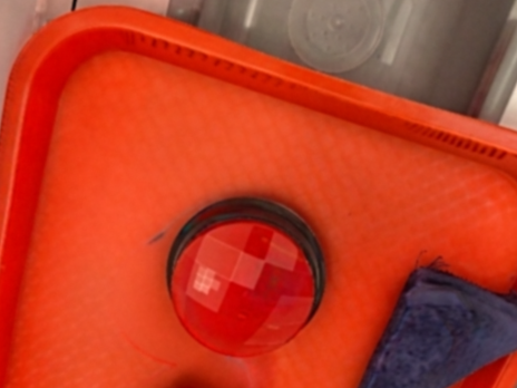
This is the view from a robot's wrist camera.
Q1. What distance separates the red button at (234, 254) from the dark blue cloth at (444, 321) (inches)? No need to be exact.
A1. 5

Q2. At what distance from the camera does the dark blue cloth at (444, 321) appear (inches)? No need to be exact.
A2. 8

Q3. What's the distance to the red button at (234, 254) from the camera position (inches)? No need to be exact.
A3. 7

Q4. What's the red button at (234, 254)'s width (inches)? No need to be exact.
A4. 3

